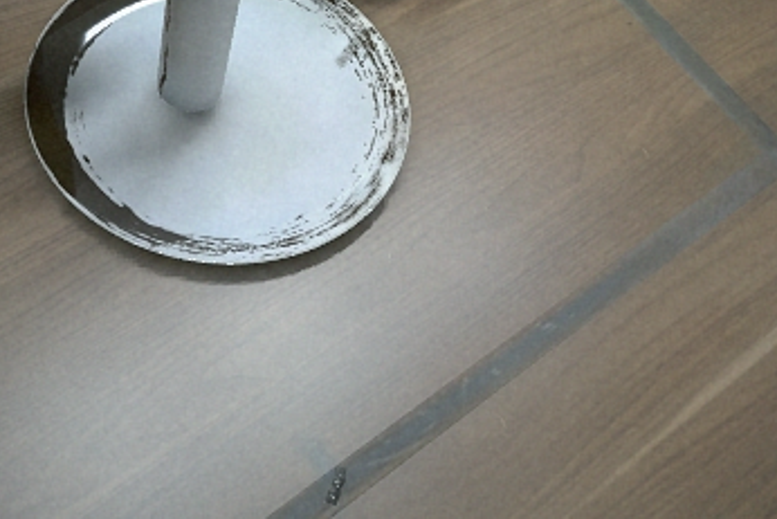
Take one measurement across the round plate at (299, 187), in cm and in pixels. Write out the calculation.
Actual size ≈ 26.0 cm
Opposite edges: (34, 147), (403, 85)
Size in pixels = √((403 − 34)² + (147 − 85)²) = 374 px
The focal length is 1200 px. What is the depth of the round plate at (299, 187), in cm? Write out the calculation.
Distance = focal length × actual size ÷ size in pixels = 1200 × 26.0 ÷ 374 = 83.4 cm
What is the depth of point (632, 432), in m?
0.78
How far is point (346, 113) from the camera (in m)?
0.86
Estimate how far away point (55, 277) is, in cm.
74.8
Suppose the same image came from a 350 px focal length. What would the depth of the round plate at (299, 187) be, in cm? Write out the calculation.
Distance = focal length × actual size ÷ size in pixels = 350 × 26.0 ÷ 374 = 24.3 cm
